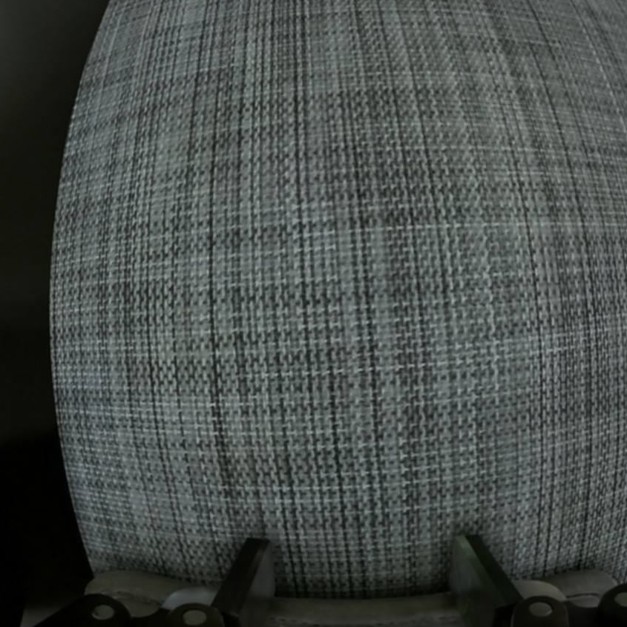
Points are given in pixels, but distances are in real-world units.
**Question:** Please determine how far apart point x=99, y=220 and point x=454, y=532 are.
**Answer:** 0.152 meters

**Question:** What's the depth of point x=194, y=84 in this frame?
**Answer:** 0.113 meters

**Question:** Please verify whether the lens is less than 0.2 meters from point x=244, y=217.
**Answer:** yes

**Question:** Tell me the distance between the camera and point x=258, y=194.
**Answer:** 0.108 meters

